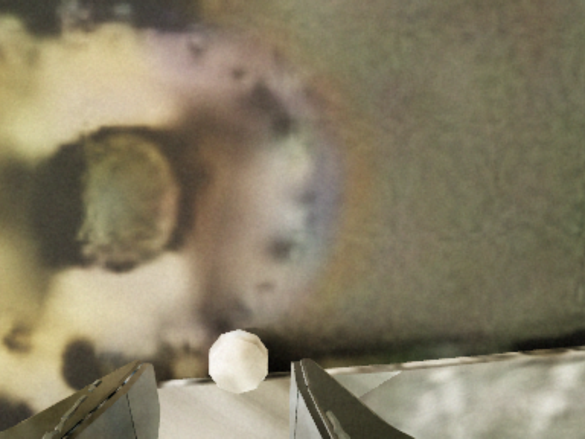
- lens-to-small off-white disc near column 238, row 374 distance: 12 centimetres
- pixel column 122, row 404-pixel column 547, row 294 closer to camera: Pixel column 122, row 404
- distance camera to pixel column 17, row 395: 12 centimetres
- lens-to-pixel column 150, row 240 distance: 12 centimetres
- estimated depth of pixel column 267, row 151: 12 centimetres
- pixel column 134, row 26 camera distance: 11 centimetres
